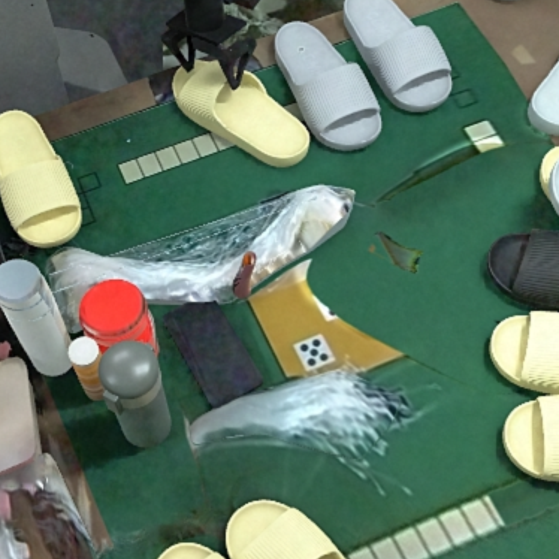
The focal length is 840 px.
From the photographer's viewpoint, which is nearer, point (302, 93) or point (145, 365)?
point (145, 365)

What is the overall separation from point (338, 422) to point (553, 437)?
25.8 centimetres

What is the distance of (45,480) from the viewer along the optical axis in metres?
1.023

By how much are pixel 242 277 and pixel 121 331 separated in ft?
0.619

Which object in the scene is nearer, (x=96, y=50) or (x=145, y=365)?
(x=145, y=365)

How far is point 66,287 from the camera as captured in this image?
1.130 meters

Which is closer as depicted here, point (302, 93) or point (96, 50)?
point (302, 93)

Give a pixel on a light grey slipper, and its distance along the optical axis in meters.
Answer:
(344,94), 1.283 meters

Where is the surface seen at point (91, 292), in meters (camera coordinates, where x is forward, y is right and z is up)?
(1.037, -0.236, -0.016)

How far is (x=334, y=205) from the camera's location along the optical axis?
121.2 centimetres

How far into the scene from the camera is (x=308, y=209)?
1.209 m

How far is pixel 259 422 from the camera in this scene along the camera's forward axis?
1099mm

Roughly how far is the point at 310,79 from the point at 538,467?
0.638 metres

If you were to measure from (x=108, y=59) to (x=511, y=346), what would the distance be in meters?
1.158

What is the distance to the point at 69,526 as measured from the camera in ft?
3.279

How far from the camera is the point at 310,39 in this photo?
139.0cm

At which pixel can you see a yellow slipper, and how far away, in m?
(257, 115), 1.313 m

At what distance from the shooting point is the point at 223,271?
1190 mm

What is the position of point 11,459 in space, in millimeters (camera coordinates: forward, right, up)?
(1004, -330, -222)
